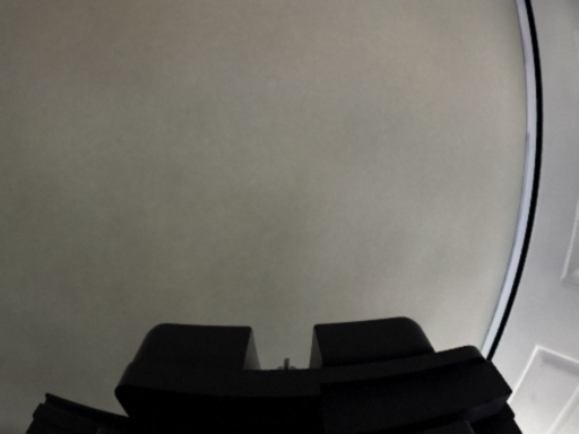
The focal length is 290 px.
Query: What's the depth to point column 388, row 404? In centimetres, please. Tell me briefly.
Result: Approximately 3 centimetres.
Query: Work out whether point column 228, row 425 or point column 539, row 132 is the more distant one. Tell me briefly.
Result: Point column 539, row 132, by depth.
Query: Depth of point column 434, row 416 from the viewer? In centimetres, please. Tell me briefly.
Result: 3 centimetres from the camera.
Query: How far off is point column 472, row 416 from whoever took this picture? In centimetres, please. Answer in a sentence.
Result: It's about 3 centimetres away.
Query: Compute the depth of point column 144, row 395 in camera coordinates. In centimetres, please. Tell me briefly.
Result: Roughly 3 centimetres.
